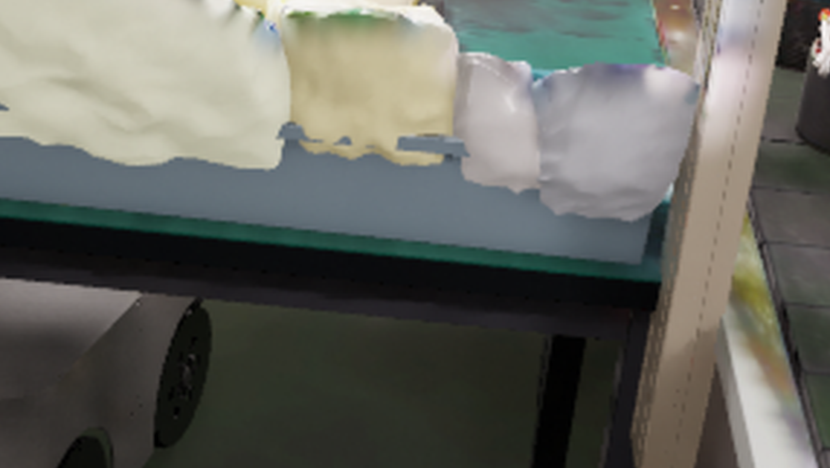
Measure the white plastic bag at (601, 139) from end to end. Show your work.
Real size ≈ 10.9 cm
Edges: (537, 136), (687, 145)
Size in the image = √((687 − 537)² + (145 − 136)²) = 150 px
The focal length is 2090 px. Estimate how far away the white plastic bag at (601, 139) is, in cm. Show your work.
Distance = focal length × real size ÷ size in the image = 2090 × 10.9 ÷ 150 = 151.9 cm
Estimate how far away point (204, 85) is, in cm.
148.8
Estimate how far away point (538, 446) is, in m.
2.278
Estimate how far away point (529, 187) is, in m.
1.553
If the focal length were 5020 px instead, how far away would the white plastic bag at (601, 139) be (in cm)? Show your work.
Distance = focal length × real size ÷ size in the image = 5020 × 10.9 ÷ 150 = 364.8 cm
